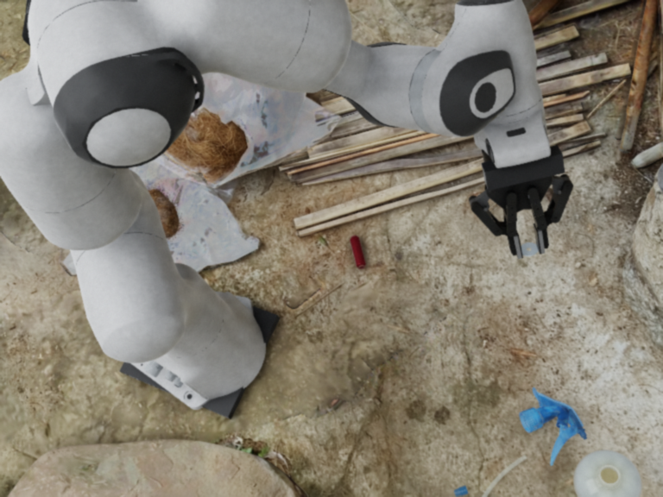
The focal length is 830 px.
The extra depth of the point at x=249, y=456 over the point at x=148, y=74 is 51 centimetres.
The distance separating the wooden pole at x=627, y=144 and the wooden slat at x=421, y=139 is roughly 31 centimetres.
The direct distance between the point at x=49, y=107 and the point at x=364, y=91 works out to 37 centimetres.
